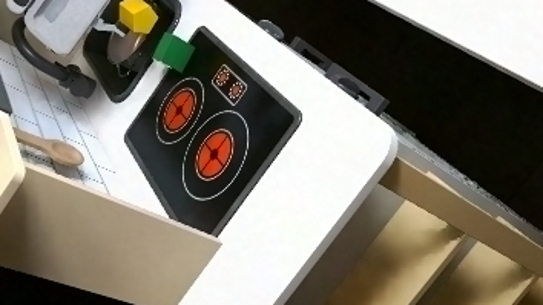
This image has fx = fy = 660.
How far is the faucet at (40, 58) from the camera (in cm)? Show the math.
Real size ≈ 11.2 cm
Opposite edges: (13, 24), (59, 81)
Apparent size = √((59 − 13)² + (81 − 24)²) = 73 px
Depth = focal length × real size ÷ apparent size = 660 × 11.2 ÷ 73 = 101.3 cm
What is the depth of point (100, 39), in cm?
114.4
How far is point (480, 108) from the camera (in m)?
1.164
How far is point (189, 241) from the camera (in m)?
0.654
